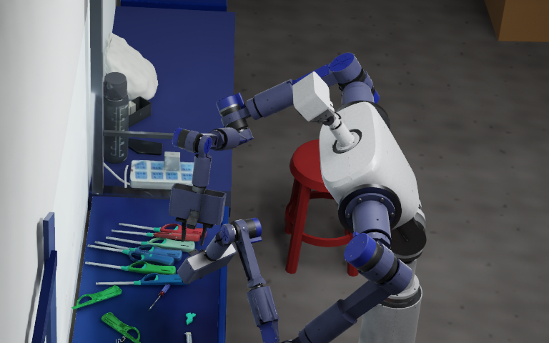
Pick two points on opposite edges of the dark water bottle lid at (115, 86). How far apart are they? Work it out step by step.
Real span: about 9.1 cm
Edge pixels: (115, 72), (115, 100)
Apparent span = 100 - 72 = 28 px
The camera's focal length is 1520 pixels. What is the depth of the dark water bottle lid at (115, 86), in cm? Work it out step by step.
Distance from the camera = focal length * real span / apparent span = 1520 * 9.1 / 28 = 494.0 cm
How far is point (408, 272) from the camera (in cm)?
382.8
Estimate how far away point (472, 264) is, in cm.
580.3
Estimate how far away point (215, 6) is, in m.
5.737
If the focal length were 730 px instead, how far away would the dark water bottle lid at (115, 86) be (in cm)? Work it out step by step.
Distance from the camera = focal length * real span / apparent span = 730 * 9.1 / 28 = 237.2 cm
